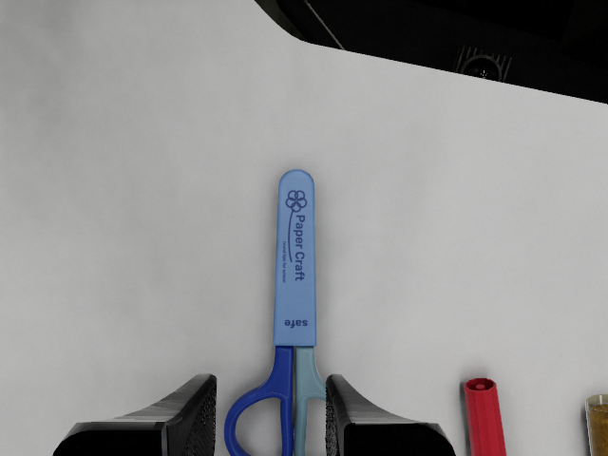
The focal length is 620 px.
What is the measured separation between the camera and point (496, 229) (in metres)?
0.241

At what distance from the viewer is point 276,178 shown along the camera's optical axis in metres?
0.238

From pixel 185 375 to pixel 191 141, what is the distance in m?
0.096

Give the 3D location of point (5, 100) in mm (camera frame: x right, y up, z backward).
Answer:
(-113, 48, -234)

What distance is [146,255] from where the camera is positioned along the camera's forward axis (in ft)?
0.802

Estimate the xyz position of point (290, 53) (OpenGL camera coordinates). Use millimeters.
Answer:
(-5, 65, -229)

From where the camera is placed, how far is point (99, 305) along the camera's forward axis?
249 millimetres

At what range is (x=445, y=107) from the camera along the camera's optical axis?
23.2 centimetres

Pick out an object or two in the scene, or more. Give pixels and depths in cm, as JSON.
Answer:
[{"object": "blue scissors", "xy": [296, 442], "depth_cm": 25.1}]

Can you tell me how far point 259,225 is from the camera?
24.2 centimetres

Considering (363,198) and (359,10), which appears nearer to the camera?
(363,198)

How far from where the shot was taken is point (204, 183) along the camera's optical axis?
23.9cm

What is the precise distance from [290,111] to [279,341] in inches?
3.51

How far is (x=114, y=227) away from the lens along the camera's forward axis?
0.796 feet

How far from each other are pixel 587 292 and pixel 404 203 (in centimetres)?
8.2

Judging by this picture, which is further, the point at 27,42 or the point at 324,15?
the point at 324,15

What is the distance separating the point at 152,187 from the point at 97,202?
0.023 meters
